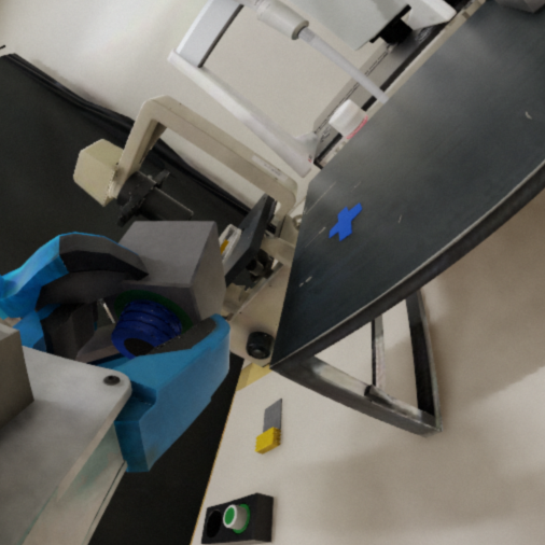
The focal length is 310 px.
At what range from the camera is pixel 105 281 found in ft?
0.542

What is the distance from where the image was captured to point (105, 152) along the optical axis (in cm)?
36.7

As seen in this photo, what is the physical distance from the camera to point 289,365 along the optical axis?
166 mm

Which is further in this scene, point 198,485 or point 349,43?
point 198,485

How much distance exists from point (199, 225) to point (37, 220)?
710 millimetres

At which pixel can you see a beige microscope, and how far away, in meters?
[107, 177], 0.367 meters

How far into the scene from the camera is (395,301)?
0.396 feet

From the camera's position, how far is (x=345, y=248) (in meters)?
0.175

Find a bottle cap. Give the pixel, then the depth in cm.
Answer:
(349,111), 30.0 cm

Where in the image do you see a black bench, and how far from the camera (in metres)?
[484,159], 0.100 metres

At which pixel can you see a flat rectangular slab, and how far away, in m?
(275, 420), 0.419 m

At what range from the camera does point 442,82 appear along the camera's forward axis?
0.568 ft

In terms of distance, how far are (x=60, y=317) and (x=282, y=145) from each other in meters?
0.322

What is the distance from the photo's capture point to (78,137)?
0.823 m

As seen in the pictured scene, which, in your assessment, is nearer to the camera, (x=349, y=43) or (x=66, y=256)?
(x=66, y=256)

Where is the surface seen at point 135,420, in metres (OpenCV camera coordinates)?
(-0.044, 0.048, 0.084)

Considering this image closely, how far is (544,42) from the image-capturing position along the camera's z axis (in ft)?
0.261

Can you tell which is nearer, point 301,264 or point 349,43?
point 301,264

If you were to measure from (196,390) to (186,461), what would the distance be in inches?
23.26

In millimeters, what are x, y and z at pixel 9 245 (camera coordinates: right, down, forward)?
(-640, -52, 548)

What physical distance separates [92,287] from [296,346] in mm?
124
